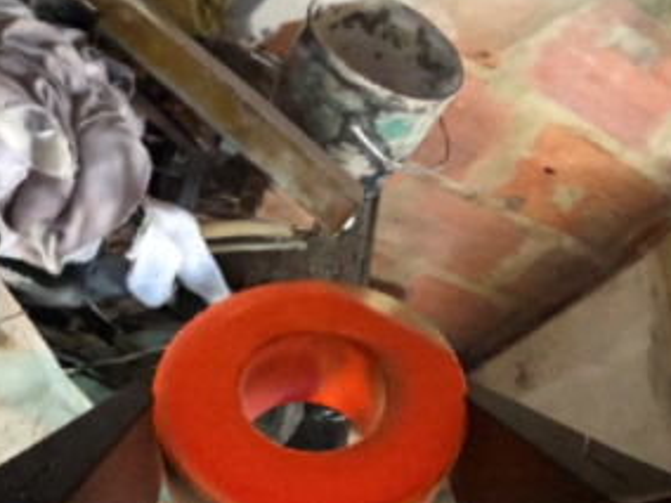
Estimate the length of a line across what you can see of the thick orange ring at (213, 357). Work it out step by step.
Physical size ≈ 4.9 cm
Edges: (155, 428), (465, 428)
Size in pixels = 465 - 155 = 310 px
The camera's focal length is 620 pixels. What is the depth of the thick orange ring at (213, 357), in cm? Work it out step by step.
Distance = focal length × physical size / size in pixels = 620 × 4.9 / 310 = 9.8 cm
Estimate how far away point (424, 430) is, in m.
0.094
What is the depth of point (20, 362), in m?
0.298
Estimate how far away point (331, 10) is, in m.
0.563
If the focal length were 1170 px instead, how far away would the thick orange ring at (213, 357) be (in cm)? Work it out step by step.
Distance = focal length × physical size / size in pixels = 1170 × 4.9 / 310 = 18.5 cm
